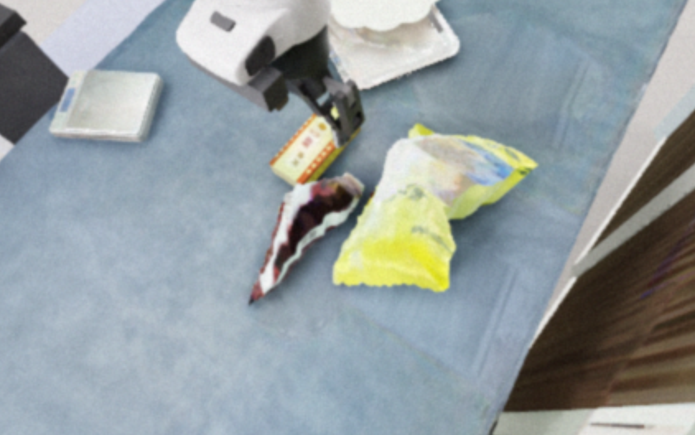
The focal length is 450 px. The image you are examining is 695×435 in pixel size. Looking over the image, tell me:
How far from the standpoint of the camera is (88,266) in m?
0.575

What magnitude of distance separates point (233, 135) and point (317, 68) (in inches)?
9.41

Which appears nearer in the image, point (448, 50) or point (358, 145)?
point (358, 145)

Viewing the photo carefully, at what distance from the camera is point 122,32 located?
4.202ft

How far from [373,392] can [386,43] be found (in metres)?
0.491

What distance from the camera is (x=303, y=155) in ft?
1.913

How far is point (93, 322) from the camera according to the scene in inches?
21.45

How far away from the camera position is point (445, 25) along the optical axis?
669 millimetres

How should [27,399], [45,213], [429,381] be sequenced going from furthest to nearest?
[45,213] > [27,399] > [429,381]

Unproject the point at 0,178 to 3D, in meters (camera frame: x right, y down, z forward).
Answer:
(-0.438, -0.047, 0.639)

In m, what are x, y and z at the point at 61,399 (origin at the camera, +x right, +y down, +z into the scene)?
(-0.303, 0.198, 0.512)

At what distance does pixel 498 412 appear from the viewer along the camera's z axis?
17.87 inches

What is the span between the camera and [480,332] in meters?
0.492

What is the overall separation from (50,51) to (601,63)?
1301 mm

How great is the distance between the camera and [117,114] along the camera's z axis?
644 mm

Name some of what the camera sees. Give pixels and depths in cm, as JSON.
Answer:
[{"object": "yellow snack bag", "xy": [415, 210], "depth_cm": 47.2}, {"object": "digital scale", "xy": [97, 96], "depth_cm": 65.9}, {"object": "brown white snack bag", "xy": [302, 231], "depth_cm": 51.9}]

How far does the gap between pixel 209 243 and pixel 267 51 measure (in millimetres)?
278

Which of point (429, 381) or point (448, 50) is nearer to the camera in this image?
point (429, 381)
